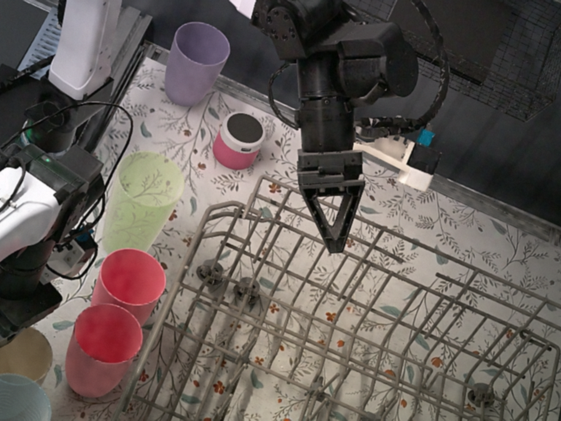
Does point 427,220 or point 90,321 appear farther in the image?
point 427,220

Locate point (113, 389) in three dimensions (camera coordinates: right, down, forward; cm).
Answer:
(-19.8, 21.3, 161.8)

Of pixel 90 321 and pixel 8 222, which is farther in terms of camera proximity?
pixel 90 321

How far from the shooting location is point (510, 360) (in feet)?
5.546

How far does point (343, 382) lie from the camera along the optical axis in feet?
5.670

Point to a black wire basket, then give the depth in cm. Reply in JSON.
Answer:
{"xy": [544, 61], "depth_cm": 177.8}

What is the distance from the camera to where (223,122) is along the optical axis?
1.844m

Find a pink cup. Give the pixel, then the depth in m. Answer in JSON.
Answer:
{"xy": [88, 362], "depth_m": 1.524}

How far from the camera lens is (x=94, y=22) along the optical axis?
1.551 metres

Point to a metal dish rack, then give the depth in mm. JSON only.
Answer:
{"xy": [247, 284], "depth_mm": 1718}

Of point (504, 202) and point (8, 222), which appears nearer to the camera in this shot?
point (8, 222)

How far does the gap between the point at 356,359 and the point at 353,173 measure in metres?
0.398

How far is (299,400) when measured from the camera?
5.553ft

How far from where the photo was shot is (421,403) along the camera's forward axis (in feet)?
5.735

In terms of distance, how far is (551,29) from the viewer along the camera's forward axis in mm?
1810

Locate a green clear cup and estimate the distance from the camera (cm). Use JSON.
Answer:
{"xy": [139, 184], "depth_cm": 170.6}

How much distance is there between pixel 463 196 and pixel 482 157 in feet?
0.211

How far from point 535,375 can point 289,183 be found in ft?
1.385

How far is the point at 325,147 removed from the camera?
1.401 metres

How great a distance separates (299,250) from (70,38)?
1.447ft

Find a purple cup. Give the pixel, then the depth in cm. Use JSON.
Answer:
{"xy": [185, 64], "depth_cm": 183.1}

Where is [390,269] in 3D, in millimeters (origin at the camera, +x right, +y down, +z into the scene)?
(150, 80, 1860)
